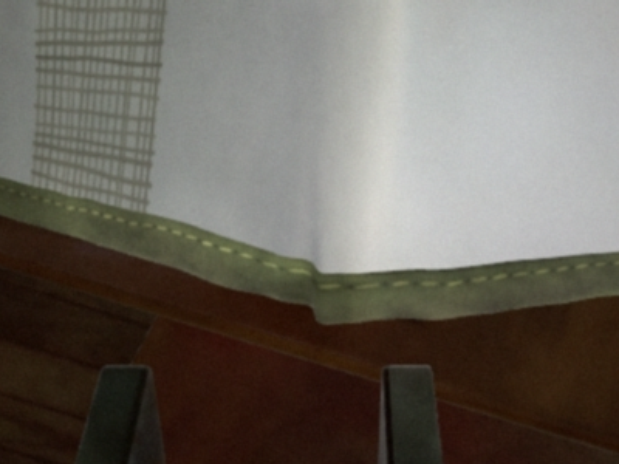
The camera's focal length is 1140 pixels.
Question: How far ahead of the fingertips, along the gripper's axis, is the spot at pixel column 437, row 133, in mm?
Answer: 90 millimeters in the pointing direction.

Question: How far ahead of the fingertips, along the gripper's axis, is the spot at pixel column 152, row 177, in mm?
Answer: 123 millimeters in the pointing direction.

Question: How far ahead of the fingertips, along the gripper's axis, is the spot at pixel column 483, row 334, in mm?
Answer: 222 millimeters in the pointing direction.

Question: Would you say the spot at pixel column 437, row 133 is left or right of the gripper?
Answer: That's right.

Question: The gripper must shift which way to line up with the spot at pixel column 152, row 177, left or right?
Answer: It's left for the spot at pixel column 152, row 177.

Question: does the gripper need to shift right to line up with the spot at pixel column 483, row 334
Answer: Yes

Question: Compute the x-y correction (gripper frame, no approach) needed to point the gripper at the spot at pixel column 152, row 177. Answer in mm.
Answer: Go 36 millimeters left and 20 millimeters down.

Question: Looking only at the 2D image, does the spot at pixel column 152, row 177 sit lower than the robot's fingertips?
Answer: No.

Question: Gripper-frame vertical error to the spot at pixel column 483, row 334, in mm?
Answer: It's 133 millimeters down in the gripper's frame.

